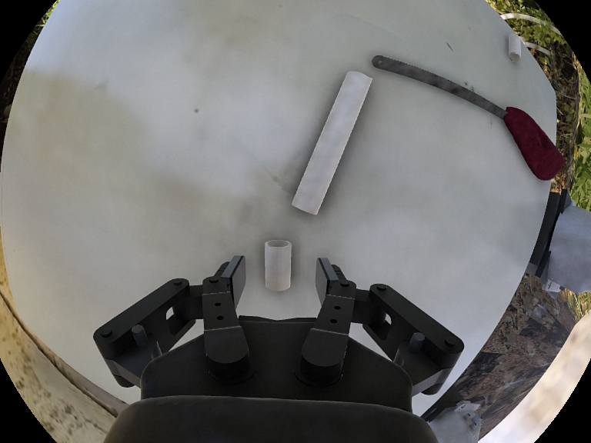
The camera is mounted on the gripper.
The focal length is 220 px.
Which lies at a shorter distance from the camera: pixel (344, 372) or the short white pipe segment at (280, 250)? Answer: pixel (344, 372)
How far back from the lens is the cloth-wrapped hacksaw blade at (525, 131) (m)? A rough figure will do. Answer: 0.15
So how far away from us is pixel (60, 303) in this picture (m)? A rough figure will do. Answer: 0.17
Is it the case that pixel (371, 48) lies farther from the camera than pixel (119, 280)? Reply YES or NO. Answer: NO
What's the z-distance of the long white pipe at (332, 149) from the camera (m)? A rough figure will do. Answer: 0.14
